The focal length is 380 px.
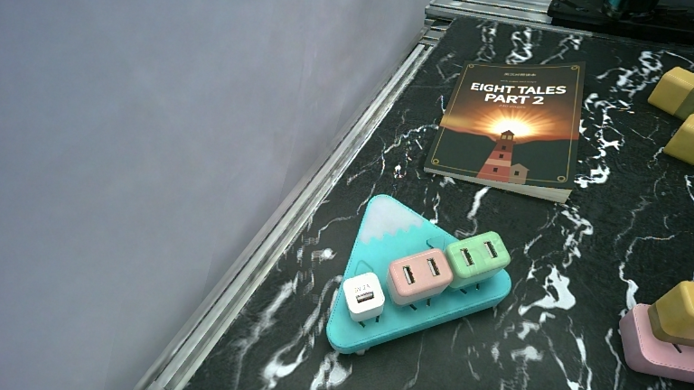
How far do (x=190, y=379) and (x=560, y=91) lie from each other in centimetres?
48.8

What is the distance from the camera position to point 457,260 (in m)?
0.265

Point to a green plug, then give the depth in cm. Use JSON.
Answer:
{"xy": [473, 257], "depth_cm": 26.5}

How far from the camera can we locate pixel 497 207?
0.383 m

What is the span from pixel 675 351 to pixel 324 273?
0.876ft

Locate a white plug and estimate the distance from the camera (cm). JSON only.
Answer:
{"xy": [363, 288], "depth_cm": 27.0}

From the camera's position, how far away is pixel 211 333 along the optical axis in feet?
1.162

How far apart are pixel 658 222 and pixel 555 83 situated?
7.73 inches

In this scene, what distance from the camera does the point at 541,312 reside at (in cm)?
31.5

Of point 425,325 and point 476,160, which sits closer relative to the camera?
point 425,325

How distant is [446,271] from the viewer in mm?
261

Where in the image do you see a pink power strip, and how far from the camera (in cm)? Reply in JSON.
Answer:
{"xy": [666, 358], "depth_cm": 26.0}

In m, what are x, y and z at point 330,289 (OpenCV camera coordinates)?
(-0.015, 0.086, 0.347)

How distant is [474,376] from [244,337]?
19.0 centimetres

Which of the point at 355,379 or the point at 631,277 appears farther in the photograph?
the point at 631,277

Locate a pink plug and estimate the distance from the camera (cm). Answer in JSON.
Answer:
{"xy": [425, 276], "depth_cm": 26.0}

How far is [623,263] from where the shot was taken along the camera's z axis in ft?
1.097

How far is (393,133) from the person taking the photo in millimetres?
464

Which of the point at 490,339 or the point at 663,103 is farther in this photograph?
the point at 663,103

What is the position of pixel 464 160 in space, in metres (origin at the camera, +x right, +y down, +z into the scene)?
(0.128, -0.038, 0.415)

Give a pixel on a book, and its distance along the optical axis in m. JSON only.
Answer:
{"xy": [529, 109], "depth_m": 0.444}

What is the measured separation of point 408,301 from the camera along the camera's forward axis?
27.7 centimetres
